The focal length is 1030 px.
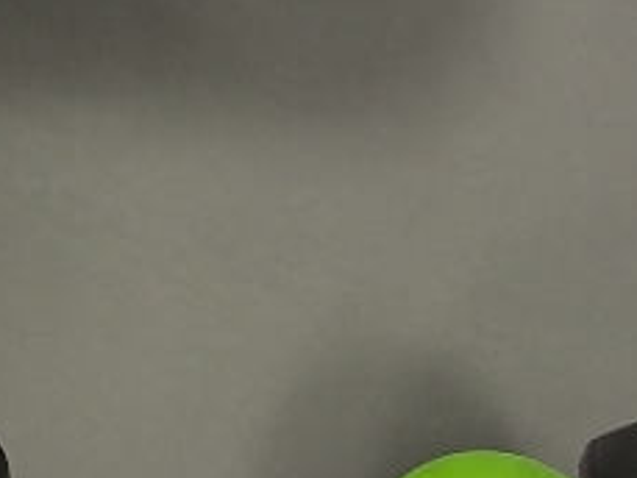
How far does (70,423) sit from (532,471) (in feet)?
0.378

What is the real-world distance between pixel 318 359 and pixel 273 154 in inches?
2.18

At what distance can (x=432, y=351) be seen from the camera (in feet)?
0.910

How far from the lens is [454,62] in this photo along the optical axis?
27.1 centimetres

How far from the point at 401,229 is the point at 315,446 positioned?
6.1 cm

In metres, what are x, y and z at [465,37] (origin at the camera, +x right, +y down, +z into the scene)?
(0.040, -0.054, 0.271)

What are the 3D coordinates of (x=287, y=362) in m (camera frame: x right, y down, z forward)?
(-0.008, 0.032, 0.273)

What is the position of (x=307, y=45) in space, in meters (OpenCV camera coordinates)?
(-0.003, -0.051, 0.266)

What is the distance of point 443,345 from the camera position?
27.8cm

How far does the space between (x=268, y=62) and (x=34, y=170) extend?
0.213 feet

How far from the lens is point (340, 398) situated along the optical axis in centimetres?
27.5

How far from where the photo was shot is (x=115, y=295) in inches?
10.45

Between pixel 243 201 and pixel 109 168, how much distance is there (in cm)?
3.5

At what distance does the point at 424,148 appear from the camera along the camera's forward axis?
0.272 metres

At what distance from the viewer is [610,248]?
0.282 meters

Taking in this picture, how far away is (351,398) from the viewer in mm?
276

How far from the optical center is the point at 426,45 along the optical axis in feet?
0.885
